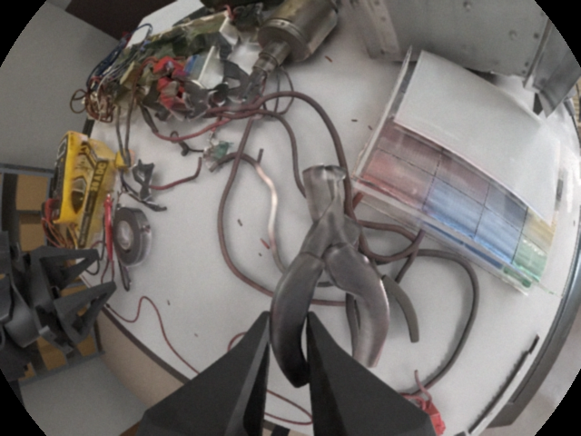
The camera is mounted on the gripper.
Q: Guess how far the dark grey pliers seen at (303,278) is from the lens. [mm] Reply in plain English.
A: Measured from the camera, the dark grey pliers seen at (303,278) are 94 millimeters away.
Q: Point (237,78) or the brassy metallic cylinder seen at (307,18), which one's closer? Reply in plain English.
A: Weighing the brassy metallic cylinder seen at (307,18) against point (237,78) for camera distance, the nearer is the brassy metallic cylinder seen at (307,18).
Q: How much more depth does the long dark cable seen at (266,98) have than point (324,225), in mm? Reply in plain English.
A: The depth of the long dark cable seen at (266,98) minus the depth of point (324,225) comes out to 66 millimeters.
